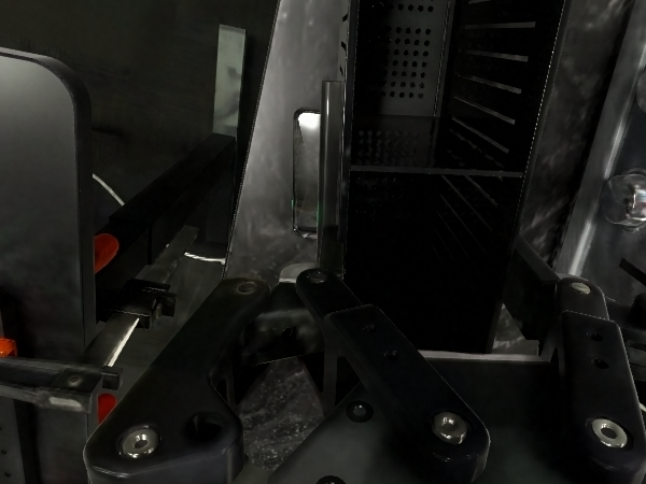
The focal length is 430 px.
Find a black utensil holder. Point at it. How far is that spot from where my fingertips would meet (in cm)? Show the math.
Where the fingertips would meet: pixel (415, 245), depth ≈ 16.8 cm
Black utensil holder: pixel (409, 67), depth ≈ 21.8 cm
Ahead = object depth − fingertip depth = 21.8 − 16.8 = 5.0 cm
Right of the fingertips ≈ 0.6 cm
Down from the fingertips ≈ -8.7 cm
Straight-line distance = √(ahead² + right² + down²) = √(5.0² + 0.6² + (-8.7)²) = 10.1 cm
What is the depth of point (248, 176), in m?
0.274
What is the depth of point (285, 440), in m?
0.365
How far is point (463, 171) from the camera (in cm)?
13.6
